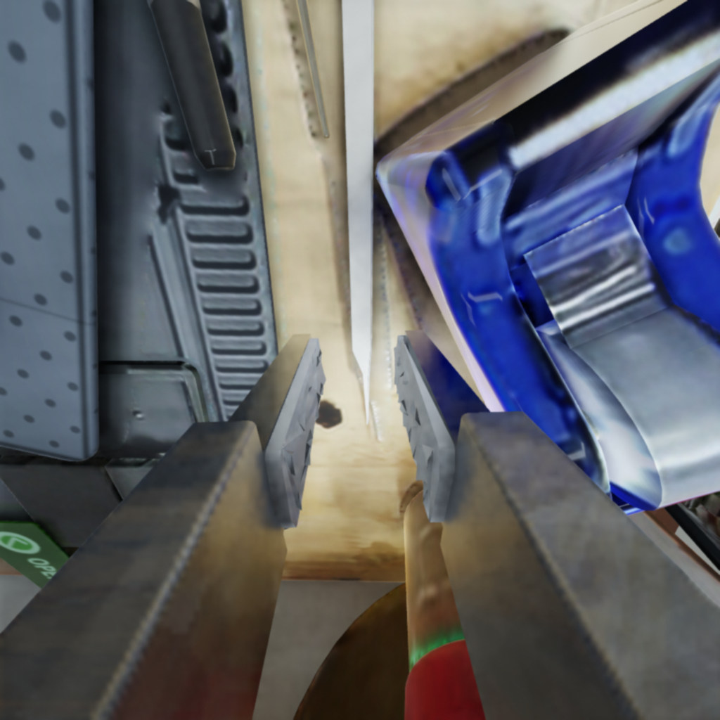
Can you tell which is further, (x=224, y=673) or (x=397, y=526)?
(x=397, y=526)

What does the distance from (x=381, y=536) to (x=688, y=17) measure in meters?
0.165

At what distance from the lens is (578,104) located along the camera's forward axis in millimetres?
34

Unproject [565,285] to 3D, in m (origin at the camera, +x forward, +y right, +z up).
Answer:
(0.053, 0.039, 0.014)

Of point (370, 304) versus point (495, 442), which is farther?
point (370, 304)

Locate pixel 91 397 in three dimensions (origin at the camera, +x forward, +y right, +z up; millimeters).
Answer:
(81, -78, -11)

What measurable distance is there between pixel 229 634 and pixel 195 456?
15mm

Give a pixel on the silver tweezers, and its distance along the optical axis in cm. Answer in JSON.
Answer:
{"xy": [361, 322], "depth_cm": 8.3}

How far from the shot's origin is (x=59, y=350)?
0.074 meters

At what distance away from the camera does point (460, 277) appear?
0.182ft

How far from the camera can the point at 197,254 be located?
0.244ft

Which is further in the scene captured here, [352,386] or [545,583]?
[352,386]

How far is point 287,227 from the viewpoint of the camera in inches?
2.96

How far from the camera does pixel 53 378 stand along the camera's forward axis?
7.8cm

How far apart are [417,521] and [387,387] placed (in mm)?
56

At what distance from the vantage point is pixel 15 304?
0.226 ft

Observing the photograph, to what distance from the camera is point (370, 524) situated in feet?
0.432

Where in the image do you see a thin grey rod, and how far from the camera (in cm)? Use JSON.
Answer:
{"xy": [304, 15], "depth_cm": 5.5}

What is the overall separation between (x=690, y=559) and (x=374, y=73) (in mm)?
296
